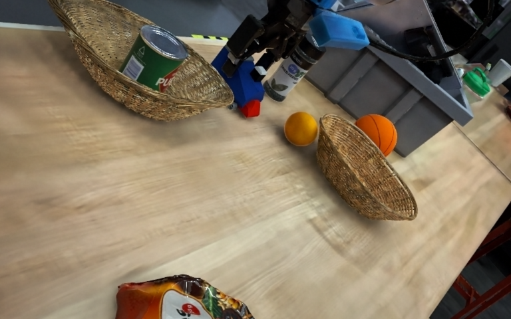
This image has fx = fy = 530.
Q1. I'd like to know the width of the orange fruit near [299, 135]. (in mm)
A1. 56 millimetres

